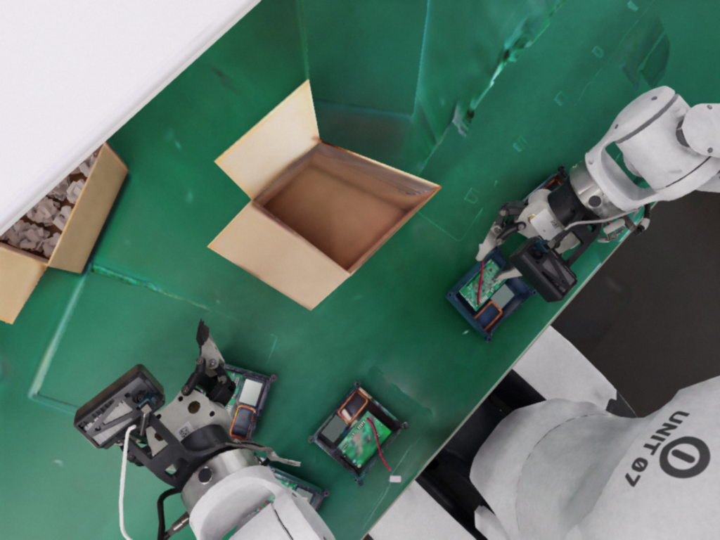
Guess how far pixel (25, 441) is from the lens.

78.7 cm.

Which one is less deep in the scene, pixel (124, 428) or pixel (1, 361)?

Pixel (124, 428).

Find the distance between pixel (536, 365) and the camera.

137.5 cm.

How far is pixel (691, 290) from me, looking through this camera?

185.8 cm.

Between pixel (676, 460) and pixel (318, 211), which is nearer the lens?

Pixel (676, 460).

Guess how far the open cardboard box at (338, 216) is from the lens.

87.0 cm.

